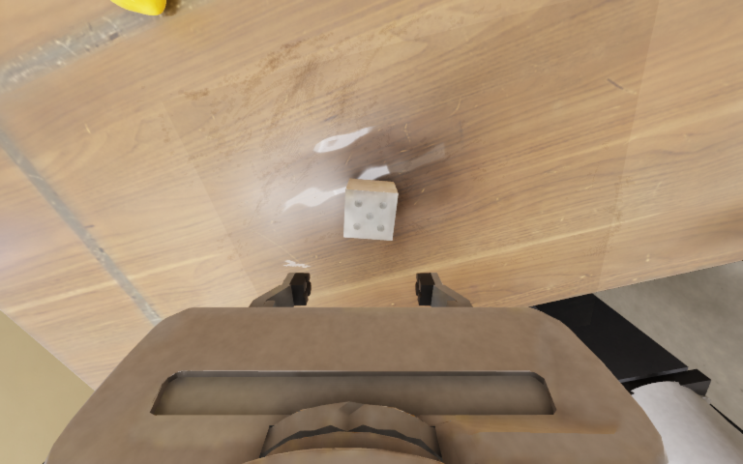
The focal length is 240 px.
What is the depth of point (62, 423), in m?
1.122
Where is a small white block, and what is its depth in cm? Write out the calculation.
Location: (371, 222)
Opposite edges: (344, 207), (395, 211)
Size in pixels = sqrt((395 - 344)**2 + (211 - 207)**2) = 51 px
True size ~ 5.3 cm
Distance from the camera = focal length * true size / size in pixels = 240 * 5.3 / 51 = 24.9 cm
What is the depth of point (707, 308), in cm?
74.4
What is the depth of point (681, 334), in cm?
84.0
